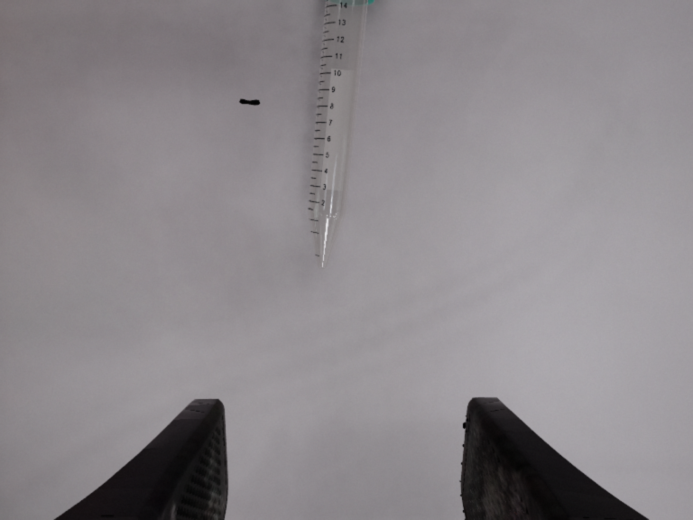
Next: depth of pixel (282, 487) minus depth of pixel (521, 511).
Answer:
About 185 millimeters.
distance from camera to the test tube @ (331, 174)?
Answer:
Approximately 240 millimeters.
Tell me the distance between the camera and pixel (115, 464).
Answer:
Roughly 271 millimeters from the viewpoint.
What is the distance between the camera and pixel (283, 80)?
Answer:
252 millimeters, roughly.
Estimate the camera's range to pixel (404, 414).
Answer:
The camera is 269 millimeters from pixel (404, 414).
Taking 190 millimeters as the threshold, is pixel (460, 517) beyond it from the camera?
Answer:
Yes.
Say the depth of pixel (64, 366).
Answer:
About 266 millimeters.
Q: distance between pixel (404, 414) and the test tube @ (331, 174)?
Answer:
Around 110 millimeters.
